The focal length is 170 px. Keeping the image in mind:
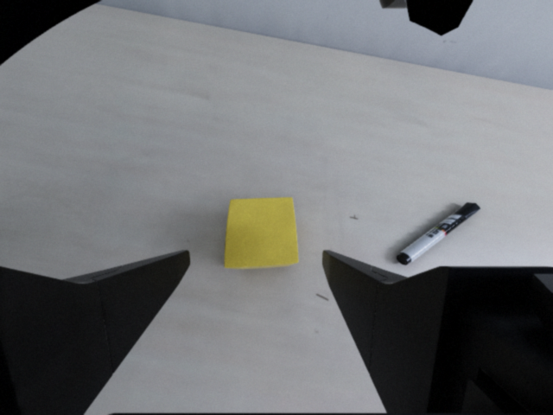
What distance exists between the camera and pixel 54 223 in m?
0.19

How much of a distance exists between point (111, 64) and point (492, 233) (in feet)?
2.13

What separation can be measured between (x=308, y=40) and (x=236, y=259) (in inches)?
18.32

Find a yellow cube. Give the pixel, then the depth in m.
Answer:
(260, 234), 0.143 m

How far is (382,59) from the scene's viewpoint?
360 millimetres

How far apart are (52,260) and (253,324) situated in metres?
0.22

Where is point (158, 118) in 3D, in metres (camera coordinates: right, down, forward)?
(-0.180, -0.135, 0.254)

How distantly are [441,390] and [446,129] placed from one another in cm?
41.0

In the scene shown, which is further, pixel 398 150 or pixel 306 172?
pixel 398 150

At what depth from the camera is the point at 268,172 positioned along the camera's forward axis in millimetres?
235

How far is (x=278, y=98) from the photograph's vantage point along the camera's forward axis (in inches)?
11.42

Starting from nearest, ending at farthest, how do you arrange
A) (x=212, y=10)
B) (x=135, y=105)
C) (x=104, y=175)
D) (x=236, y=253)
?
(x=236, y=253)
(x=104, y=175)
(x=135, y=105)
(x=212, y=10)

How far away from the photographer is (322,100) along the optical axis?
0.30m

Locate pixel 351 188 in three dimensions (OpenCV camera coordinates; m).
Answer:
(0.106, -0.026, 0.236)

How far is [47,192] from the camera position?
20.0 cm

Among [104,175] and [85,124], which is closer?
[104,175]

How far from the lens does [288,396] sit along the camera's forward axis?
15.1 centimetres

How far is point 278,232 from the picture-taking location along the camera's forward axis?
0.477 ft
